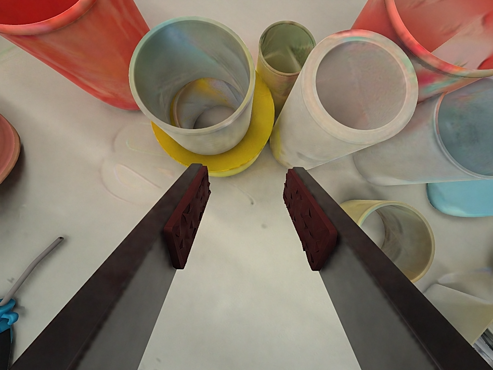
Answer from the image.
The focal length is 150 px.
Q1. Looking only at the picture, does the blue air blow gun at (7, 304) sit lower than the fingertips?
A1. yes

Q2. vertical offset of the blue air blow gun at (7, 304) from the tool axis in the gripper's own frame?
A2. down by 18.5cm

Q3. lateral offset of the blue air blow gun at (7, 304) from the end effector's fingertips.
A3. left by 29.6cm

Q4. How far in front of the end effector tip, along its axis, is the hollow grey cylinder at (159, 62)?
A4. 9.6cm

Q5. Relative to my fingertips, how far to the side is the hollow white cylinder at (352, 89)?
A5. right by 10.5cm

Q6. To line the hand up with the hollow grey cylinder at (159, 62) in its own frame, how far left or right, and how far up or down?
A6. left by 7.2cm, up by 6.2cm

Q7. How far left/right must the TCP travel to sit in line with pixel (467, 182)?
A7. right by 30.0cm

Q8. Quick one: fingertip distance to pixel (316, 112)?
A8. 7.5cm

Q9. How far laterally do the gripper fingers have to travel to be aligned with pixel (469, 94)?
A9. right by 22.8cm

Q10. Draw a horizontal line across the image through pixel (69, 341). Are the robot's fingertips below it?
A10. no

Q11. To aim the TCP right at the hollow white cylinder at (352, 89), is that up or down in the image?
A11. up

